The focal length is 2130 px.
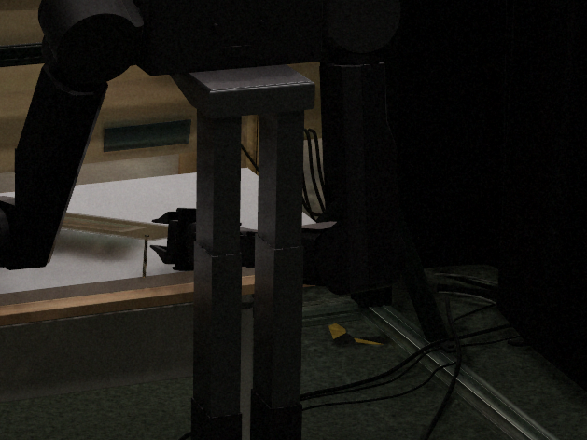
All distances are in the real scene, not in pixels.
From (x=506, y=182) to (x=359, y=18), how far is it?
188.1 centimetres

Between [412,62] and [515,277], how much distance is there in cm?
57.1

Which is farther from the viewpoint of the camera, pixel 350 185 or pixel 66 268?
pixel 66 268

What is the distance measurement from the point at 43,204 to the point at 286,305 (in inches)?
15.10

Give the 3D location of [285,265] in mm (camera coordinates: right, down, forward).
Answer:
(-12, 64, 3025)

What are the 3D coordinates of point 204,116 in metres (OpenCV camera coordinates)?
(-0.123, -0.145, 2.950)

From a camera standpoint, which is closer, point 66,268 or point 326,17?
point 326,17

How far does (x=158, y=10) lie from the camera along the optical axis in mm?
2930

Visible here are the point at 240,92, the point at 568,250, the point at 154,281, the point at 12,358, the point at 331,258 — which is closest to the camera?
the point at 240,92

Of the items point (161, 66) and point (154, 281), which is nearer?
point (161, 66)

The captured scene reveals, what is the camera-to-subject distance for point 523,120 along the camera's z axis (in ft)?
15.553

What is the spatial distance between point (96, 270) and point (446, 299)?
1766mm

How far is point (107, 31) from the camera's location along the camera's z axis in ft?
9.575

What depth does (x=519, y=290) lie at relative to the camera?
16.087 ft

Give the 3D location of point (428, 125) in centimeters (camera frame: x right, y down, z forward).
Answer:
(32.6, -22.8, 514.0)

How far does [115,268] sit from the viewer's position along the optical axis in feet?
11.570

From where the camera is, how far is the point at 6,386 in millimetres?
3915

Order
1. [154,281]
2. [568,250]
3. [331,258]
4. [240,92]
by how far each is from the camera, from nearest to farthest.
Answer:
[240,92] → [331,258] → [154,281] → [568,250]

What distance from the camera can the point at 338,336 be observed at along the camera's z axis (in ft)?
16.238

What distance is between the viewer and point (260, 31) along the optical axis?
2.998 meters

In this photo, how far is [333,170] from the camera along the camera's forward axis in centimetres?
311.0

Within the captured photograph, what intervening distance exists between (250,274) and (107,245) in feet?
0.850

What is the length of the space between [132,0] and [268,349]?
539 mm
